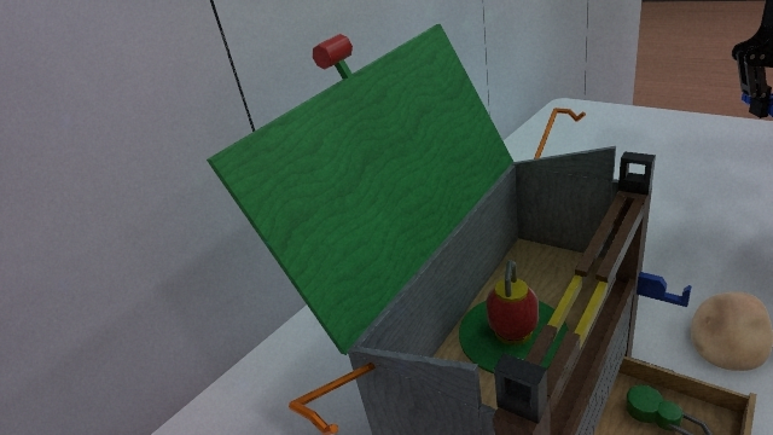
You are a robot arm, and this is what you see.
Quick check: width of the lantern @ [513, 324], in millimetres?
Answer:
Approx. 34 millimetres.
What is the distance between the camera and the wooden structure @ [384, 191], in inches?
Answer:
Approx. 12.3 inches.
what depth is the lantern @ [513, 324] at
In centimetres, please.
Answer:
Approx. 32.6 centimetres.
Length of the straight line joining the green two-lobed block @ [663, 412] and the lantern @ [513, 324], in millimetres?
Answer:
Approx. 152 millimetres.
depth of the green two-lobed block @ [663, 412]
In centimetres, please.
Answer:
Approx. 37.9 centimetres.
